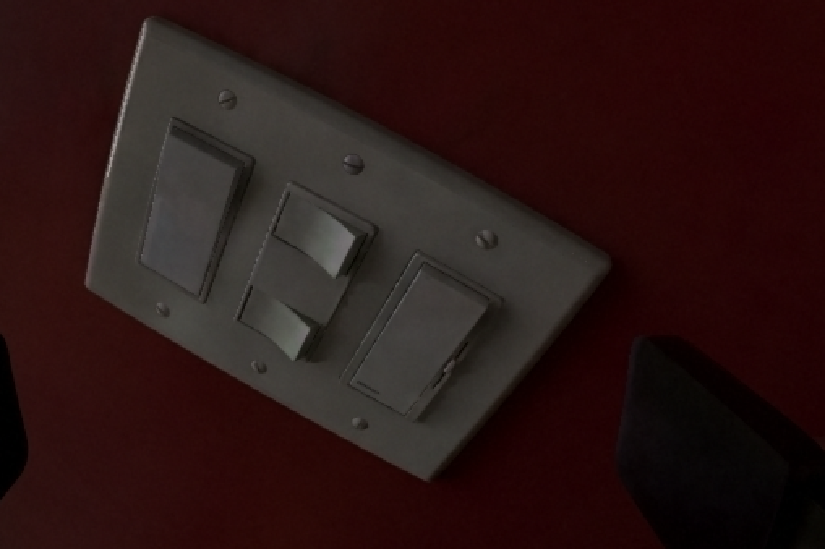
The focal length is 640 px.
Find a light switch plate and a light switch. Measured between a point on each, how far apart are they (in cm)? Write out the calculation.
Light switch plate: pixel (290, 143), depth ≈ 19.7 cm
Light switch: pixel (188, 162), depth ≈ 20.5 cm
Offset in the image plane ≈ 3.5 cm
Depth offset = 20.5 - 19.7 = 0.8 cm
Total distance = sqrt(offset in the image plane^2 + depth offset^2) = sqrt(3.5^2 + 0.8^2) = 3.6 cm
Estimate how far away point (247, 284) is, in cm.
23.0
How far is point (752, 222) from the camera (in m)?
0.17
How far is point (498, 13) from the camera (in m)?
0.17
